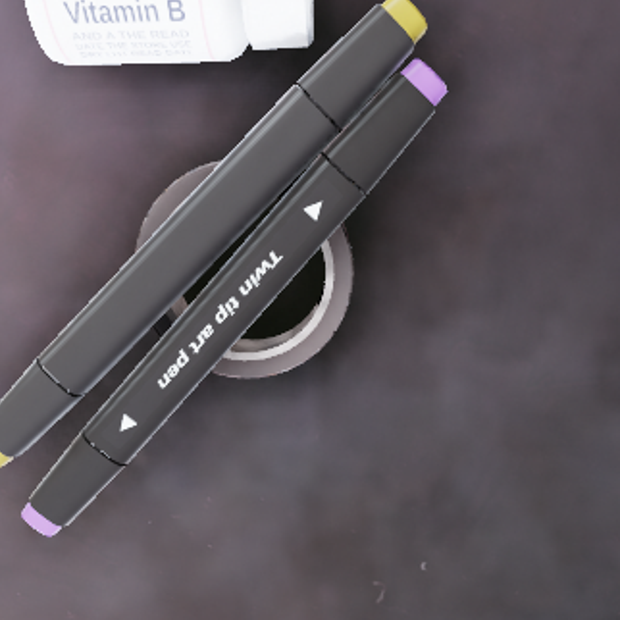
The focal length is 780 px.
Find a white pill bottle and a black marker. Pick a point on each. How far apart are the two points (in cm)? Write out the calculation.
White pill bottle: pixel (153, 6), depth ≈ 16.8 cm
Black marker: pixel (158, 380), depth ≈ 19.1 cm
Difference across the image ≈ 8.1 cm
Depth difference = 19.1 − 16.8 = 2.3 cm
Straight-line distance = √(difference across the image² + depth difference²) = √(8.1² + 2.3²) = 8.4 cm
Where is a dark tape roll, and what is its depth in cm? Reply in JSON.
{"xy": [287, 357], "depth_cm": 20.4}
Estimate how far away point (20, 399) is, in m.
0.193
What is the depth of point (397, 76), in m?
0.175
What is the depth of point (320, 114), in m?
0.175
